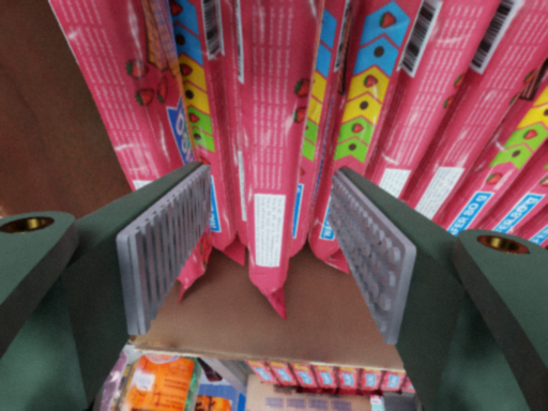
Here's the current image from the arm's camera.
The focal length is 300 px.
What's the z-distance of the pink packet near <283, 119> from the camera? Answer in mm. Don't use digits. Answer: One hundred thirteen millimetres
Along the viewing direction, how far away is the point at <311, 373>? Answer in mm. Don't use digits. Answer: Five hundred ninety millimetres
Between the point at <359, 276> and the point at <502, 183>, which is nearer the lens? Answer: The point at <359, 276>
